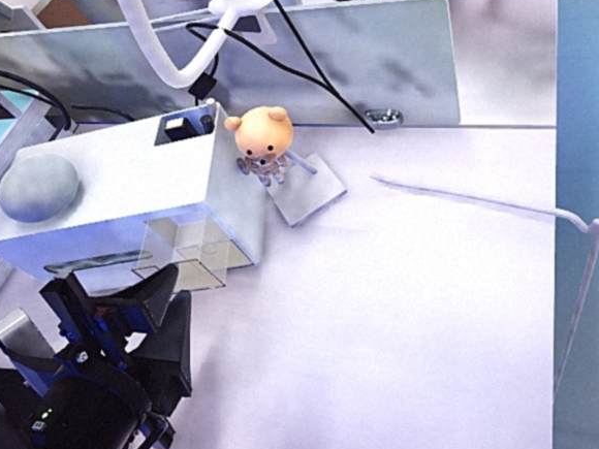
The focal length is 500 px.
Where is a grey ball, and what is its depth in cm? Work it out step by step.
Location: (34, 177)
Endpoints: (14, 164), (61, 211)
Size in pixels = sqrt((61 - 14)^2 + (211 - 164)^2) = 66 px
True size ≈ 5.5 cm
Depth = focal length * true size / size in pixels = 500 * 5.5 / 66 = 41.7 cm
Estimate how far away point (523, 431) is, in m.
0.34
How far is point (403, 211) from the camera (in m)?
0.48
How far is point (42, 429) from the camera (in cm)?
27.8
